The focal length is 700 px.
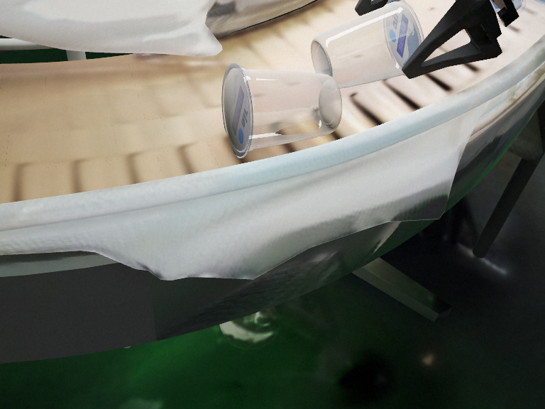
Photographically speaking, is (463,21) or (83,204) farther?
(463,21)

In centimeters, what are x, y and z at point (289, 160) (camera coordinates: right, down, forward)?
(1.2, -3.1, 48.8)

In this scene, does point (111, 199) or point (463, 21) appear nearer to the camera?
point (111, 199)

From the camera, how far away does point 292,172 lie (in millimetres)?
490

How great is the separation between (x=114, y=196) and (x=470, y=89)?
294 millimetres

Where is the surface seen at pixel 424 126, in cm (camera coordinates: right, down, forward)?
(11.7, -6.0, 53.2)

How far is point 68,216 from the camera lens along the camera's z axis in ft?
1.48

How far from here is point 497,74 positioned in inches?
22.62

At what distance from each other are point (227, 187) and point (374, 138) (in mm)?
118

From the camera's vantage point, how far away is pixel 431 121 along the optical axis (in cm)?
53.5

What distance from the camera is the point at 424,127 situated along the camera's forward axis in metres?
0.53

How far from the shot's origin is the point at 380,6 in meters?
0.64

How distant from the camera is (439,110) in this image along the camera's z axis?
53.8cm

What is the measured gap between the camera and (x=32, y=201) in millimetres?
449

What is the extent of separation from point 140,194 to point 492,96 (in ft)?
0.99

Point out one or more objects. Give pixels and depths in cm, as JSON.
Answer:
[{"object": "curved guide rail", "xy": [390, 131], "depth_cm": 51.9}, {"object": "clear plastic cup", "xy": [286, 109], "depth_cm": 53.1}]

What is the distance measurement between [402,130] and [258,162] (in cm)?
11.8

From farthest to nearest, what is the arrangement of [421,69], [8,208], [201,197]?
[421,69] > [201,197] > [8,208]
